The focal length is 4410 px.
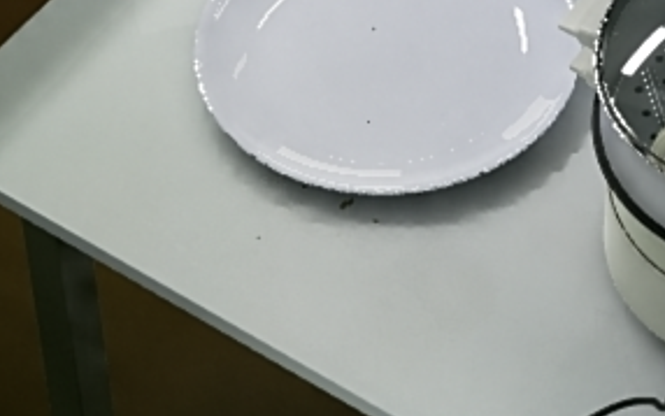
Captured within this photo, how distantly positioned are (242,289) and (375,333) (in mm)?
113

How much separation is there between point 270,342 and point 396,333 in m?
0.097

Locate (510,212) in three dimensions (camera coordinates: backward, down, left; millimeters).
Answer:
(-3474, 4, -140)

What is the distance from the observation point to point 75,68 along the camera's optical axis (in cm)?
359.3

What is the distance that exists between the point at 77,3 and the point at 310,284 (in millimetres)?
362

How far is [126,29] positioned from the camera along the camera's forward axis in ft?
11.873

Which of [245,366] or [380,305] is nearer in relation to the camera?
[380,305]

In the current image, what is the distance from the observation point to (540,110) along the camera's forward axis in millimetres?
3517

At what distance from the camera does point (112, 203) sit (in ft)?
11.478

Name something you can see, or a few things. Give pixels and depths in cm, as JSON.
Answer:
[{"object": "white plate", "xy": [440, 75], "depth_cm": 356.2}]

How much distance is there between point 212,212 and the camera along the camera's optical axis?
137.31 inches

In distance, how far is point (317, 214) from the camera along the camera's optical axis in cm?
348.1

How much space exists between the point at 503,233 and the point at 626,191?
0.643 feet

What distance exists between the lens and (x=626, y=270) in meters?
3.370

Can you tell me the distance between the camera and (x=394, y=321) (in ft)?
11.182

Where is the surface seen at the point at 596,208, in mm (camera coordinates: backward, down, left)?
(-3473, 0, -208)
